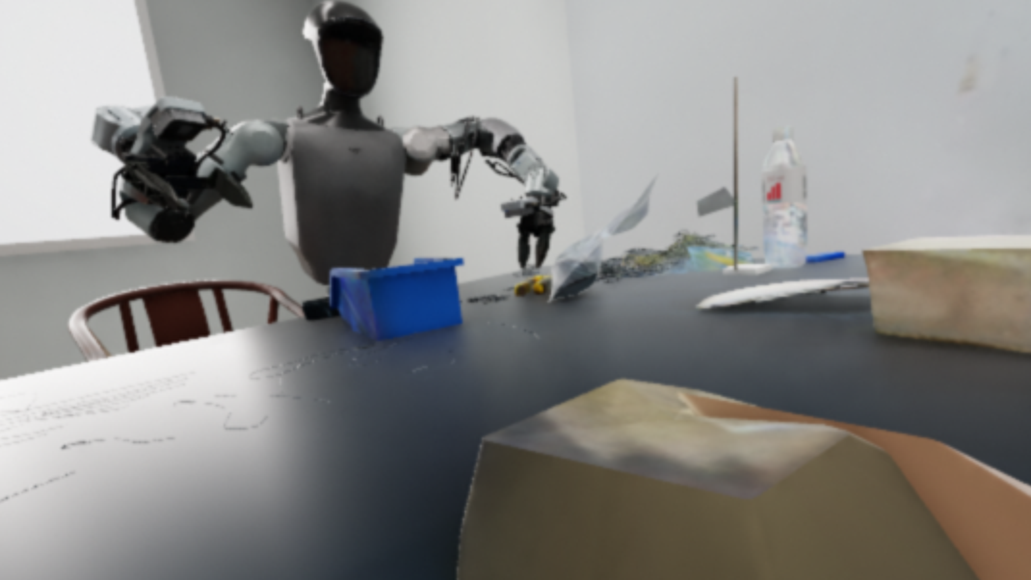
- range to the olive-tan block at (665, 538): 4.3 inches
- the blue bin at (378, 299) width, estimated: 3.2 inches
- the blue bin at (378, 299) distance from viewpoint: 23.0 inches
- depth of the armchair at (172, 303): 65.3 inches
